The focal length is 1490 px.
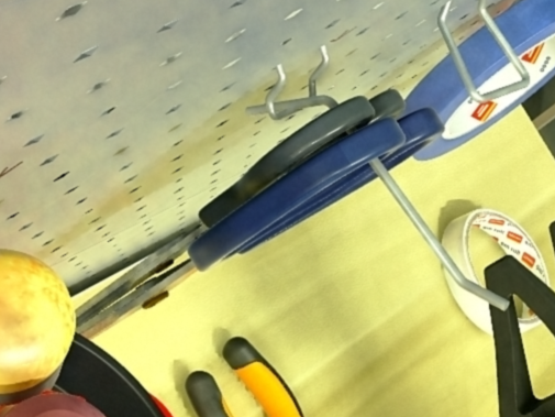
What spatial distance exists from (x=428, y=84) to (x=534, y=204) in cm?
40.3

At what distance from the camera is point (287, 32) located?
1.245ft

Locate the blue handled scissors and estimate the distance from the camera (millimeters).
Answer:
(231, 232), 438 millimeters

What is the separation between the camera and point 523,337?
0.940m

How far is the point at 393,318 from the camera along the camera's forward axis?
2.822ft

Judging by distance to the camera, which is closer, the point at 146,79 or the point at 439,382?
the point at 146,79

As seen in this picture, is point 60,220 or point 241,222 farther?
point 60,220

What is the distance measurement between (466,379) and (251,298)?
167 mm

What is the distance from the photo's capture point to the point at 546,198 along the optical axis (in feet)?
3.374

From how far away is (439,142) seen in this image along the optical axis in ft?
2.227

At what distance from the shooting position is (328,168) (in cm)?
42.0

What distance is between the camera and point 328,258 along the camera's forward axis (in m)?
0.843

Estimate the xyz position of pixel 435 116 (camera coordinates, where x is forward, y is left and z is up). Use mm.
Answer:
(470, -50, 29)

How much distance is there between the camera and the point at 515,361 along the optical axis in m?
0.616

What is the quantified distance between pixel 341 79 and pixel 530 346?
0.427 metres

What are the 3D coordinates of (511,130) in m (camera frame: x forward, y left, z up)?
(1.035, -0.163, 0.054)

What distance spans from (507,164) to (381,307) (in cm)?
20.3

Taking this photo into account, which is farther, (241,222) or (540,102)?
(540,102)
